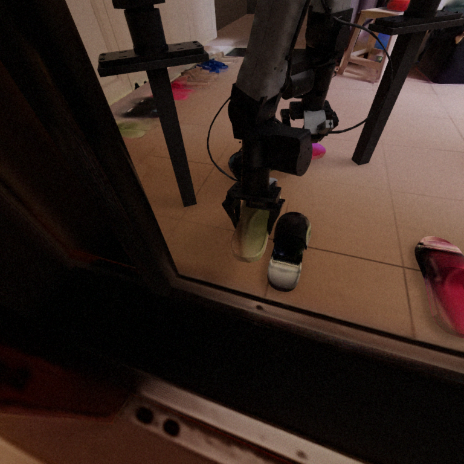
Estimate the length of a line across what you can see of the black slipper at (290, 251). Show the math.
Actual size ≈ 7.2 cm
Endpoints: (273, 247), (302, 255)
Size in the image = √((302 - 273)² + (255 - 247)²) = 30 px
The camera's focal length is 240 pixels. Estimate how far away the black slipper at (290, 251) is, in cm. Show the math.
Depth = focal length × actual size / size in the image = 240 × 7.2 / 30 = 57.6 cm
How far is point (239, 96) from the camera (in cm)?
36.2
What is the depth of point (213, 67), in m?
1.647
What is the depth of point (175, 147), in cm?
59.7
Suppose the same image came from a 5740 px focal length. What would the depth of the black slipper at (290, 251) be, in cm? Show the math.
Depth = focal length × actual size / size in the image = 5740 × 7.2 / 30 = 1377.6 cm
